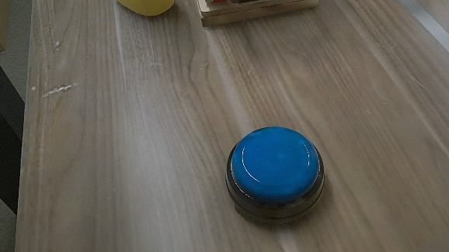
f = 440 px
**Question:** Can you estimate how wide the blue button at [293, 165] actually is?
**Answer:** 0.084 metres

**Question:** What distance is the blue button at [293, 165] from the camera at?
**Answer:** 0.357 metres

